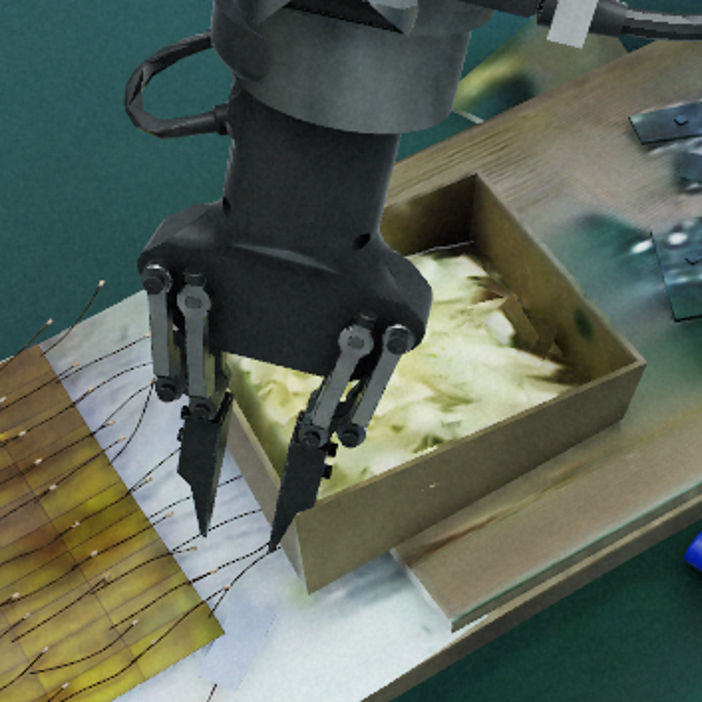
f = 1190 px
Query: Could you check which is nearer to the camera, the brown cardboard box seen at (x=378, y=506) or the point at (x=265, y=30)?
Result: point at (x=265, y=30)
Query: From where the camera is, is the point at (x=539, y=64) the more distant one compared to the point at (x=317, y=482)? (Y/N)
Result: Y
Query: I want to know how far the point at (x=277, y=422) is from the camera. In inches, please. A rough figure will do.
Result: 25
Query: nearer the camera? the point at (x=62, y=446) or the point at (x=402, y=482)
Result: point at (x=402, y=482)
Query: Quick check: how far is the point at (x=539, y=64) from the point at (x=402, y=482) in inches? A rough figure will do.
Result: 60
